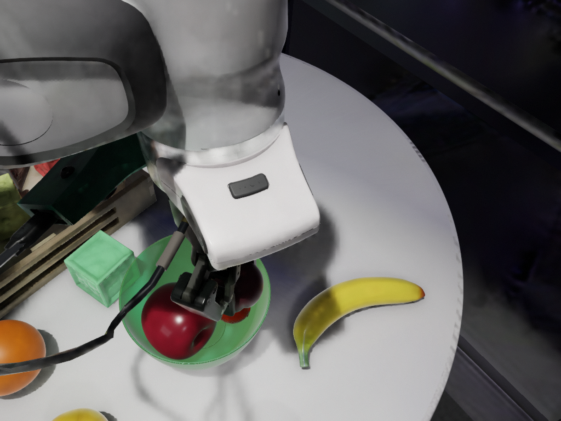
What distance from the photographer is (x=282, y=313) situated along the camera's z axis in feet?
1.795

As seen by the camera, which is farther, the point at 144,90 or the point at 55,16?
the point at 144,90

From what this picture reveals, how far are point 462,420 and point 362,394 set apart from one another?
124.9 cm

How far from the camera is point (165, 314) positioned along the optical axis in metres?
0.457

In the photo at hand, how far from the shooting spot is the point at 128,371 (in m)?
0.491

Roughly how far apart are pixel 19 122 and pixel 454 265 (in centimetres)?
55.5

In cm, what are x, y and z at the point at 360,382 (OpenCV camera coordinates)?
(8.7, 18.7, 50.1)

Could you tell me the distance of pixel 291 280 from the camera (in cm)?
57.8

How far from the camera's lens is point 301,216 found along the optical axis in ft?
0.789

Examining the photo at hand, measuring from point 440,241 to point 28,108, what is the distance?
0.564 m

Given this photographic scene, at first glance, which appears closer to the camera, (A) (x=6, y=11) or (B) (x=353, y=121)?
(A) (x=6, y=11)

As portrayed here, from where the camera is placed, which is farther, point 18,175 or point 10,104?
point 18,175

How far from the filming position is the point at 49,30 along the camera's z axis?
0.519 feet

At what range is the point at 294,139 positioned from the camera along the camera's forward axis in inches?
29.42

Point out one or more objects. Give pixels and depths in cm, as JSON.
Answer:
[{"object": "green block", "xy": [88, 271], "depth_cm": 50.7}, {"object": "yellow banana", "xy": [315, 313], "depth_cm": 51.0}]

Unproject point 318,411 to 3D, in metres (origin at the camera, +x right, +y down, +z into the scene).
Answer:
(0.039, 0.210, 0.479)

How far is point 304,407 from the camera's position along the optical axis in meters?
0.480

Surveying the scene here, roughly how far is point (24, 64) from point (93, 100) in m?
0.027
